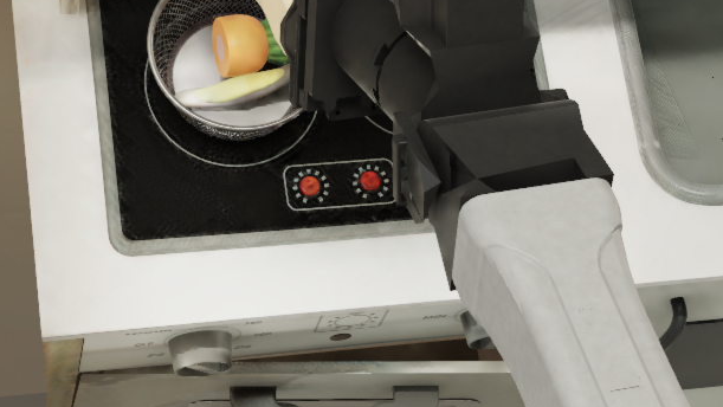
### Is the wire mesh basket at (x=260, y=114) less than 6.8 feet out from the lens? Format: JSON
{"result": true}

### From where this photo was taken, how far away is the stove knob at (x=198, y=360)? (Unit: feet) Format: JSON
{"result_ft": 4.0}

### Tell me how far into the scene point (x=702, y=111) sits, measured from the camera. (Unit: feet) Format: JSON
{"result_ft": 4.4}

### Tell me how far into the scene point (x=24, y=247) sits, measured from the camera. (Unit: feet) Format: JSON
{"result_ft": 3.4}

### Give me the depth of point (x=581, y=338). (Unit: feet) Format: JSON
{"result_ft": 2.5}

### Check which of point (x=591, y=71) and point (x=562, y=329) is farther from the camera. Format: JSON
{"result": "point (x=591, y=71)"}

